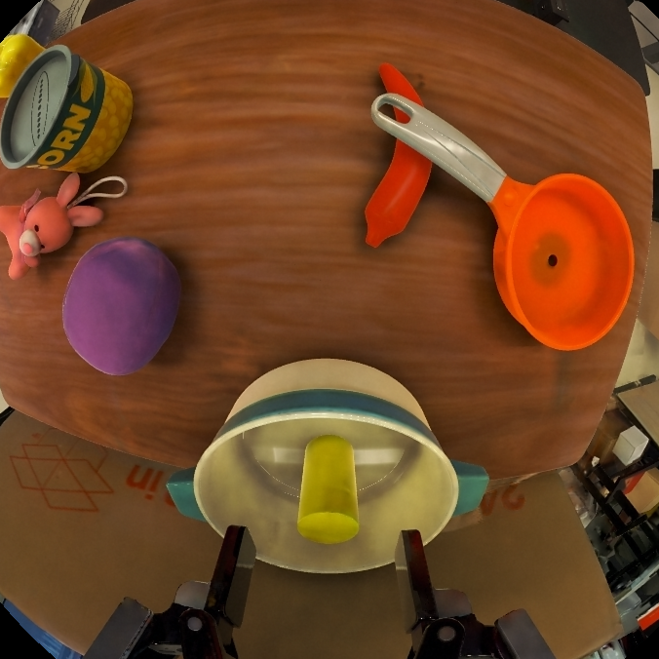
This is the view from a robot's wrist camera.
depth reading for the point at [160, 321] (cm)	11.8
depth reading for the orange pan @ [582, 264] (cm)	13.1
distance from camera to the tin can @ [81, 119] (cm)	8.3
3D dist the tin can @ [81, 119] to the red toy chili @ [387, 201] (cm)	15.2
